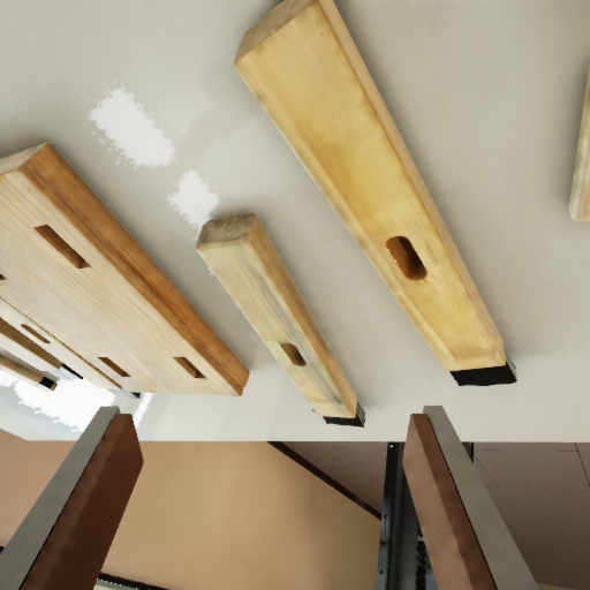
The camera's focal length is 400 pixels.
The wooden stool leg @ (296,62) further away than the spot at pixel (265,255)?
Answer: No
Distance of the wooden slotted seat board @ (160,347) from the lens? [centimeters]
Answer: 30.7 centimeters
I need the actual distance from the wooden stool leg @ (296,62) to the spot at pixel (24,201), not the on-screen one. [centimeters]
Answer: 16.2 centimeters
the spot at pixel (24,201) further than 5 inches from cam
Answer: Yes
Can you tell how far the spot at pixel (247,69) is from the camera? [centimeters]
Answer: 13.7 centimeters
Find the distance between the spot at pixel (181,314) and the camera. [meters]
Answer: 0.283 meters
